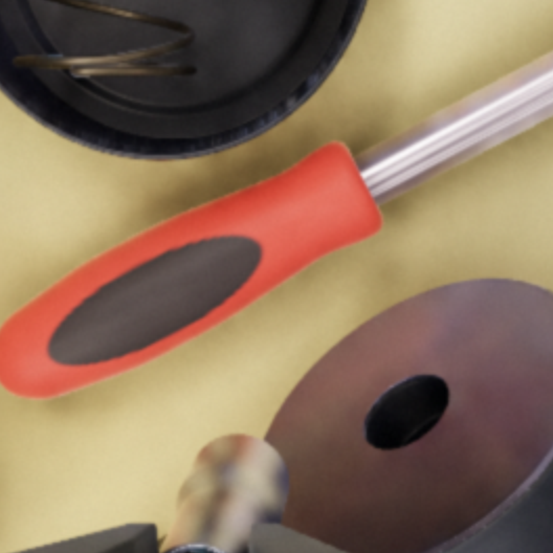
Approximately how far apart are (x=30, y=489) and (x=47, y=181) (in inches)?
2.32

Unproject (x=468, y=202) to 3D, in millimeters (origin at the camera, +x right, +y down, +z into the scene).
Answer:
(34, -13, 185)

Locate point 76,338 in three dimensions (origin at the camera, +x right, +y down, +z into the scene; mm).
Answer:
(-33, 10, 169)

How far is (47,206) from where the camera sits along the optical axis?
0.607 ft

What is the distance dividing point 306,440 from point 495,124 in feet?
0.189

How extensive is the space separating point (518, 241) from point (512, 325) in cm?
4.1

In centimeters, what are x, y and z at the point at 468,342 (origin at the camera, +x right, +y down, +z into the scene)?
(2.8, 1.0, 15.2)

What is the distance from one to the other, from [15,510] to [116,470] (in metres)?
0.021

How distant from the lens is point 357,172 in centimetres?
16.5

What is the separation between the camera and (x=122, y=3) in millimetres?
175

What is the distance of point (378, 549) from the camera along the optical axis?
13.1cm

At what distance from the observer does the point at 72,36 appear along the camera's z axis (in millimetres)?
176

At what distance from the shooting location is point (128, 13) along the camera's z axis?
0.174 m

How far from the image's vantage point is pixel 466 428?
0.138m

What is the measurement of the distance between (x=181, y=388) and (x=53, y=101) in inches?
2.22

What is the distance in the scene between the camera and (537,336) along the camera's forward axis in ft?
0.472

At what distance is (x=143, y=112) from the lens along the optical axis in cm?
18.0

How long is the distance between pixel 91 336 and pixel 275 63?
0.181ft
